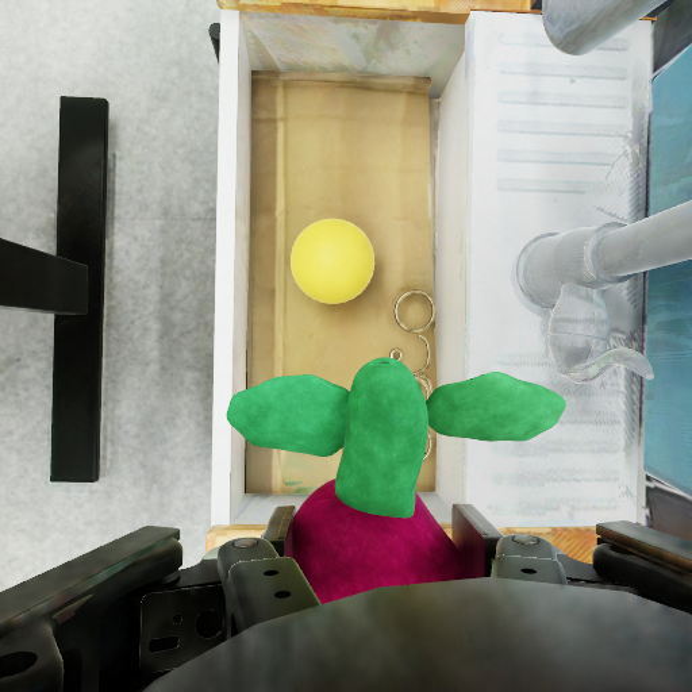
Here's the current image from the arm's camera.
Input: Give me the depth of the yellow ball at (x=326, y=272).
[A] 37 centimeters
[B] 9 centimeters
[C] 18 centimeters
[D] 4 centimeters
Output: [A] 37 centimeters
Input: Distance from camera: which is greater, the metal rings at (x=429, y=391) or the purple toy vegetable at (x=348, y=550)?
[A] the metal rings
[B] the purple toy vegetable
Output: [A] the metal rings
Input: camera to pixel (x=316, y=407) distance pls
[A] 13 centimeters
[B] 5 centimeters
[C] 3 centimeters
[D] 8 centimeters
Output: [A] 13 centimeters
Input: How far into the scene is pixel (x=466, y=287), counting from the camera?
[A] 34 centimeters
[B] 56 centimeters
[C] 94 centimeters
Output: [A] 34 centimeters
Input: distance camera pixel (x=549, y=187)
[A] 5 centimeters
[B] 34 centimeters
[C] 10 centimeters
[D] 18 centimeters
Output: [B] 34 centimeters
